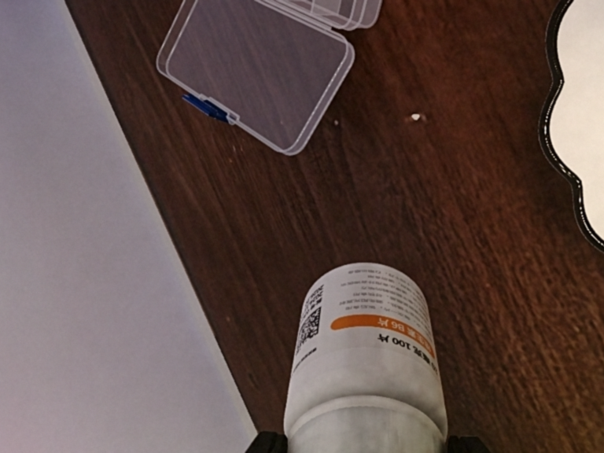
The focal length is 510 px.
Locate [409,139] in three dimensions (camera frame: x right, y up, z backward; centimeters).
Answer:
(5.5, 4.4, -25.6)

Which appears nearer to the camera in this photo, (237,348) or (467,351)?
(467,351)

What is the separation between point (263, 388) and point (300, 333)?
0.332 metres

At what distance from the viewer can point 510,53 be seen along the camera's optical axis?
20.8 centimetres

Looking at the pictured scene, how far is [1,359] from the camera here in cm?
40.7

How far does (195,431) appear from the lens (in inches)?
18.58

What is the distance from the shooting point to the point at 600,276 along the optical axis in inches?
8.11

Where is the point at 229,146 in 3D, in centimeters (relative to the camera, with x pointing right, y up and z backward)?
(-5.1, 5.7, -36.7)

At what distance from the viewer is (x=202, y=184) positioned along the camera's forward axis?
0.406 meters

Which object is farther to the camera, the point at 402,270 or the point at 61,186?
the point at 61,186

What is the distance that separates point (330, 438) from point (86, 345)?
41.1 cm

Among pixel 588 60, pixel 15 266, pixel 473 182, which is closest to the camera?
pixel 588 60

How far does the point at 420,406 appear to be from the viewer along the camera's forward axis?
0.299ft

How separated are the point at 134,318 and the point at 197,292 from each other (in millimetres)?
63

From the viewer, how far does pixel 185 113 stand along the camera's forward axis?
1.294 ft

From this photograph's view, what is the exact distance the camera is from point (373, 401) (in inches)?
3.42

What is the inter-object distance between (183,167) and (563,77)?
31.7cm
